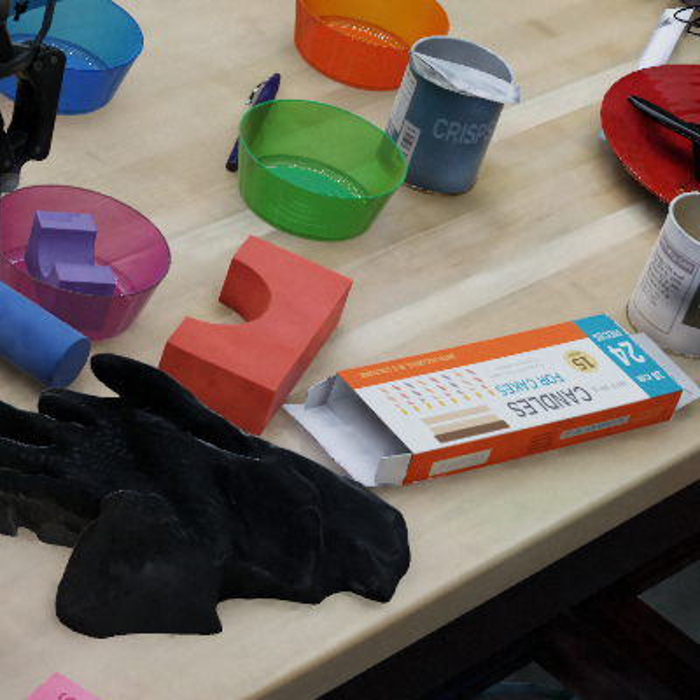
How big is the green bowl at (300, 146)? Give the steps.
Actual span ~ 10.9 cm
Edge pixels: (238, 146), (391, 197)
Span in pixels = sqrt((391 - 238)**2 + (197 - 146)**2) = 161 px
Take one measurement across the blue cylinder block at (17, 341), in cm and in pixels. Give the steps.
Actual span ~ 3.8 cm
Edge pixels: (5, 360), (40, 308)
Span in pixels = sqrt((40 - 5)**2 + (360 - 308)**2) = 63 px
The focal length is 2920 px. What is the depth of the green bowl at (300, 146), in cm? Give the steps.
Depth = focal length * actual span / span in pixels = 2920 * 10.9 / 161 = 197.7 cm
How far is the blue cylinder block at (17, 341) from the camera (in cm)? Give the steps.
Depth = focal length * actual span / span in pixels = 2920 * 3.8 / 63 = 176.1 cm
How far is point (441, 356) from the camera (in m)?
1.861
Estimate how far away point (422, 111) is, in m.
2.038
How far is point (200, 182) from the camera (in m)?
2.009
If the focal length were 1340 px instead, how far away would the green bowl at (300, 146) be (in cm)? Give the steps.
Depth = focal length * actual span / span in pixels = 1340 * 10.9 / 161 = 90.7 cm
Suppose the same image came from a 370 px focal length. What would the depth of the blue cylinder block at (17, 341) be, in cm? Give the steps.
Depth = focal length * actual span / span in pixels = 370 * 3.8 / 63 = 22.3 cm
